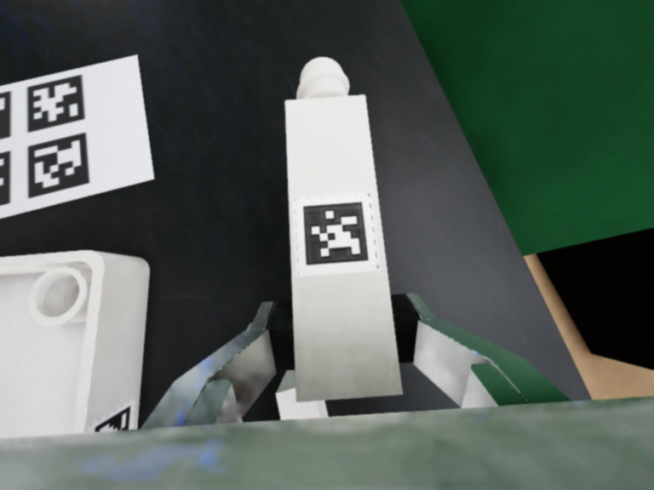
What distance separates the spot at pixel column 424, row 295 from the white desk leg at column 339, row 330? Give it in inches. 4.2 in
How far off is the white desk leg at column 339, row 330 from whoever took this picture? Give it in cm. 6.1 cm
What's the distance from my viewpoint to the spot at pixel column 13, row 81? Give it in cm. 18.3 cm
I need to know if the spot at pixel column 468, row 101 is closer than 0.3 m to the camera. no
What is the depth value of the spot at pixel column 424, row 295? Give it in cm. 14.5 cm
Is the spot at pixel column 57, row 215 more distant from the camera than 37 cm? no
